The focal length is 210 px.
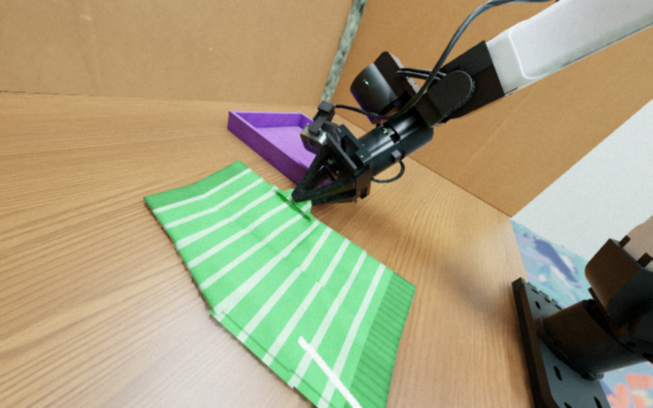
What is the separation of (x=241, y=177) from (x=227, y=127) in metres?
0.21

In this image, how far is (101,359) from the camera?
0.14 metres

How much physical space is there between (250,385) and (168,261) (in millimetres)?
131

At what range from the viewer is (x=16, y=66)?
11.49 inches

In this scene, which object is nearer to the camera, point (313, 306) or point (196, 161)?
point (313, 306)

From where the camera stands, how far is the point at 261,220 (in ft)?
0.85

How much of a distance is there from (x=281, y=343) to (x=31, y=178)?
29.8 cm

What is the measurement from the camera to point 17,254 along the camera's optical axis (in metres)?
0.17

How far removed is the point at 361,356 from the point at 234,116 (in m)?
0.44

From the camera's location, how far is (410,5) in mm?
645

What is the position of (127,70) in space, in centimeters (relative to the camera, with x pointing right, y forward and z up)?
(-35.1, 37.9, 23.5)

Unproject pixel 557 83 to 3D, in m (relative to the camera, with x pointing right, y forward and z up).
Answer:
(0.578, 0.538, 0.301)

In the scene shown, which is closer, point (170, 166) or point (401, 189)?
point (170, 166)

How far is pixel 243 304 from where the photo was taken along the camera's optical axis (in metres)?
0.19

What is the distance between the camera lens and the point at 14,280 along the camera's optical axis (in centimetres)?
15.6

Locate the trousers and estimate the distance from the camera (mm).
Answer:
(224, 235), 235 mm

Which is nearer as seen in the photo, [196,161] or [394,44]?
[196,161]

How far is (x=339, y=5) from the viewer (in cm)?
65.5
